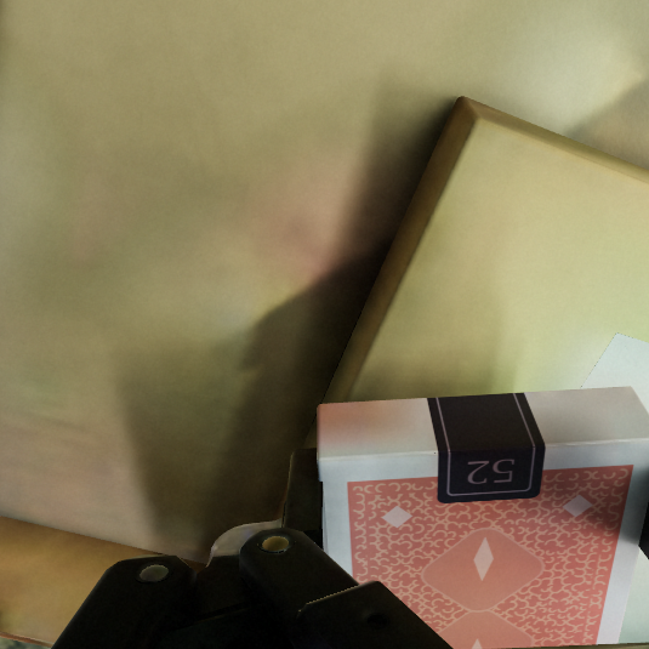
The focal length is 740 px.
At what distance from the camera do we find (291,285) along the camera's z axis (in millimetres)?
200

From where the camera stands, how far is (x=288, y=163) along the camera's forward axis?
18.4 centimetres

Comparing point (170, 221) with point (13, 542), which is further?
point (13, 542)

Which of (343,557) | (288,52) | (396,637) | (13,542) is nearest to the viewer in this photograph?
(396,637)

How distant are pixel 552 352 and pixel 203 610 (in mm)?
110

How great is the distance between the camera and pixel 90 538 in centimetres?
24.2

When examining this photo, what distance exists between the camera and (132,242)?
0.194 m

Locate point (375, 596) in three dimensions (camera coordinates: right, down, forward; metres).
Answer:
(0.006, 0.034, 0.093)

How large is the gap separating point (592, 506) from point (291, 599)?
0.241 feet

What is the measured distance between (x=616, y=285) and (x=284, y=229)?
0.271 ft

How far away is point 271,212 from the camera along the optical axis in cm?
19.0

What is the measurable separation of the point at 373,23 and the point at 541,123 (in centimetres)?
4.7

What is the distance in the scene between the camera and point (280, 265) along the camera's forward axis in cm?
19.7

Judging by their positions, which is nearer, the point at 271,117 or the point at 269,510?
the point at 271,117

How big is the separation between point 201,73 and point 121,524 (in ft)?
0.475

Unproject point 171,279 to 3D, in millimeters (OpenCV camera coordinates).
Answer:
(-41, -12, 199)

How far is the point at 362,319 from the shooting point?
0.199m

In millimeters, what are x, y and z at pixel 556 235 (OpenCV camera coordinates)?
(52, -20, 166)

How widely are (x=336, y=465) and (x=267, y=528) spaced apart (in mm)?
18

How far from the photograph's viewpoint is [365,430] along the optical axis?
0.145 metres

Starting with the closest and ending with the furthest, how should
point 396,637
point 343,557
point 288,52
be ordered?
1. point 396,637
2. point 343,557
3. point 288,52

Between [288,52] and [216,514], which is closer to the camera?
[288,52]

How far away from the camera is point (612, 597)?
0.159 meters
